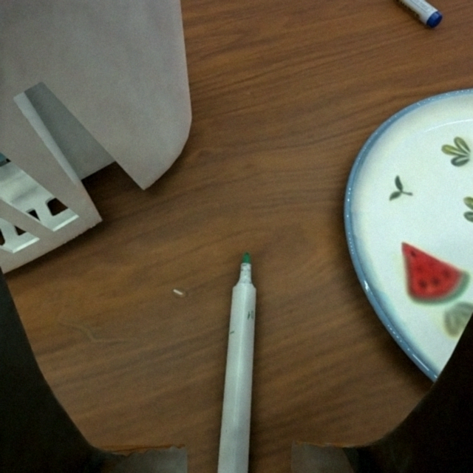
Is the point at (131, 318) found on the right side of the jaws from the camera's view?
no
teleop check: sideways distance from claw to the point at (297, 58) in millimeters? Tell me briefly.
50 mm to the right to line up with the point at (297, 58).
Give the along-axis distance from the fingertip plane to the point at (131, 318). I need it in millimeters. Tell me briefly.
The point at (131, 318) is 66 mm ahead.
what sideways move puts the gripper in line with the point at (407, 38) in millimeters? Tell me briefly.
Just about 143 mm to the right.
Tell me whether the point at (297, 58) is above or below the gripper axis in the wrist view, and how far. I need it in millimeters. Tell me briefly.
194 mm up in the wrist view.
